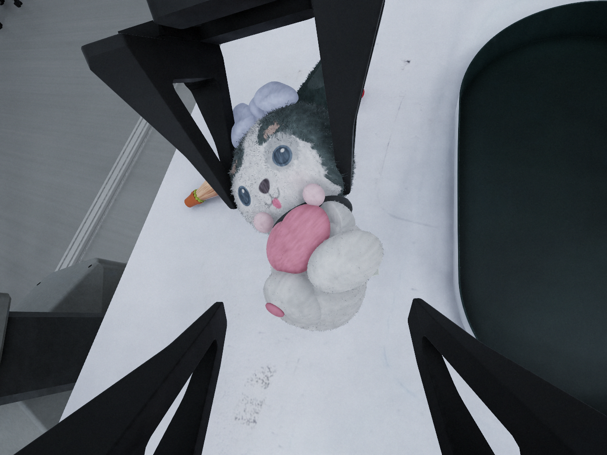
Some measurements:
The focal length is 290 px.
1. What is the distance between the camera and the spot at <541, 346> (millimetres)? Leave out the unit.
193
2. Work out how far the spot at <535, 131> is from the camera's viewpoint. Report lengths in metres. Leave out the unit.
0.23
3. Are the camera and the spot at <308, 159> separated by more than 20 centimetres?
no
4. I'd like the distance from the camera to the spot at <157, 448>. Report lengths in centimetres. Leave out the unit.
9
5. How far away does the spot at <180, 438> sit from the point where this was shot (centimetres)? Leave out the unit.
10
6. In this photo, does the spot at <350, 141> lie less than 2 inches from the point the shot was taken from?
no
